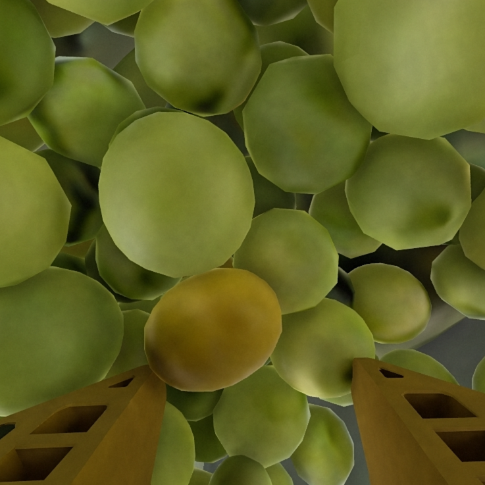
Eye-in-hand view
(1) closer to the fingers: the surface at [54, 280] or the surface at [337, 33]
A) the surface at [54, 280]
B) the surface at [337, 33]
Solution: A
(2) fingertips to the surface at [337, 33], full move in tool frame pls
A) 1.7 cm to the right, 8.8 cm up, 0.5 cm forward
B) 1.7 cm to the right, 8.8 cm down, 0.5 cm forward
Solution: A
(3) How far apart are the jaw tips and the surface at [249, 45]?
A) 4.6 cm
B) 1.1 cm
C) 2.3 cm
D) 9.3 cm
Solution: D
